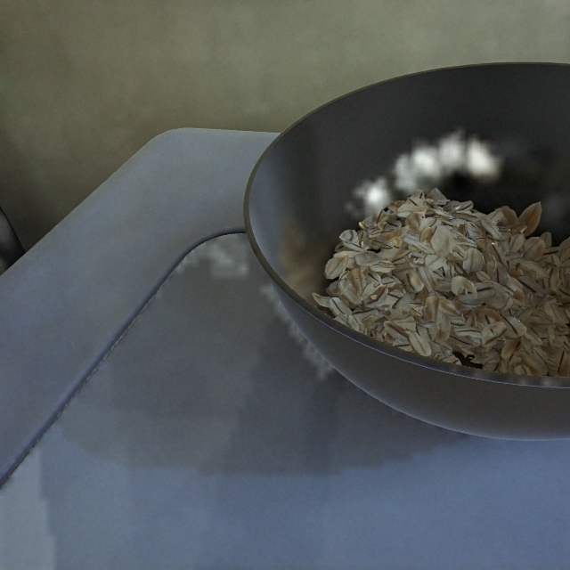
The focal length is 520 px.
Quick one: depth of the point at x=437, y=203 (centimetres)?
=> about 17.1 centimeters
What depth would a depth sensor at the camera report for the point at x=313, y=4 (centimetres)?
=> about 28.9 centimeters
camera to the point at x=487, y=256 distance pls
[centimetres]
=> about 15.7 centimeters
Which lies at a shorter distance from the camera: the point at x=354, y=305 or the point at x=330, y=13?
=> the point at x=354, y=305
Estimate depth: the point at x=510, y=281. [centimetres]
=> about 15.4 centimeters
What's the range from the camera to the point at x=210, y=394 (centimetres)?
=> about 16.2 centimeters
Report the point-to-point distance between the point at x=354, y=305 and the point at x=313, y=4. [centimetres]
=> about 21.4 centimeters
